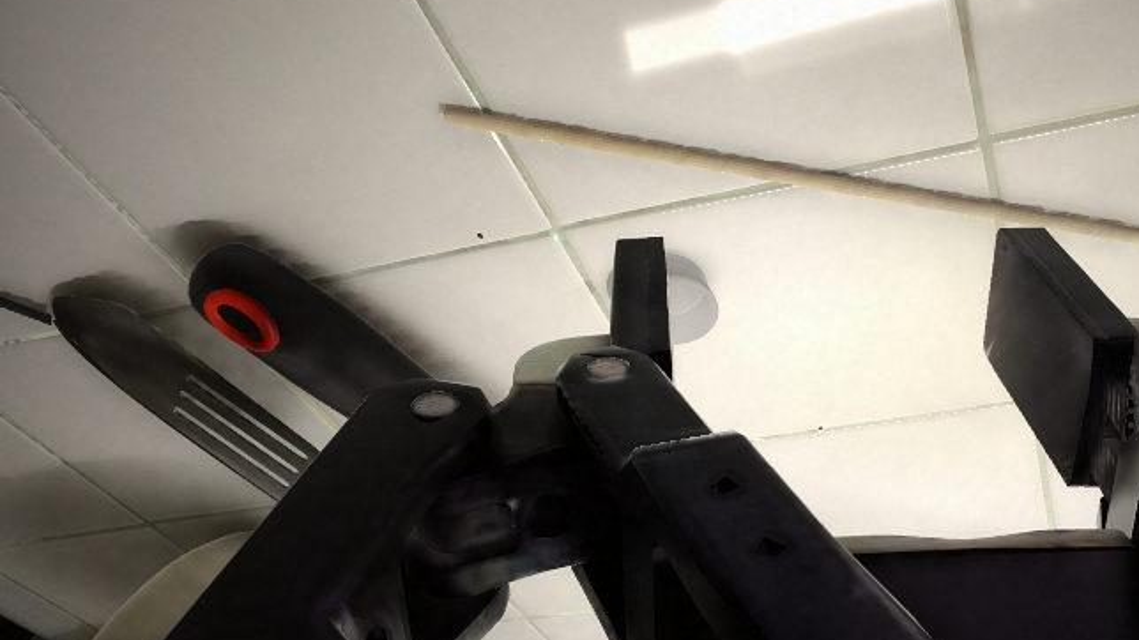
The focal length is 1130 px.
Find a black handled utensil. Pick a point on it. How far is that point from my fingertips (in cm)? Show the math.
Where the fingertips would meet: pixel (824, 287), depth ≈ 17.3 cm
Black handled utensil: pixel (271, 317), depth ≈ 30.8 cm
Ahead = object depth - fingertip depth = 30.8 - 17.3 = 13.5 cm
Right of the fingertips ≈ -13.3 cm
Down from the fingertips ≈ 0.5 cm
Straight-line distance = sqrt(ahead^2 + right^2 + down^2) = sqrt(13.5^2 + (-13.3)^2 + 0.5^2) = 19.0 cm
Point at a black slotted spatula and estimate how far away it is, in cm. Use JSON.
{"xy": [138, 370], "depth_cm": 34.3}
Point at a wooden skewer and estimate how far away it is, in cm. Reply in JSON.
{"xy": [556, 135], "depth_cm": 27.3}
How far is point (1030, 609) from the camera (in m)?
0.09
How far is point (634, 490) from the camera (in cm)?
10.2
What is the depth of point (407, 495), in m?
0.10
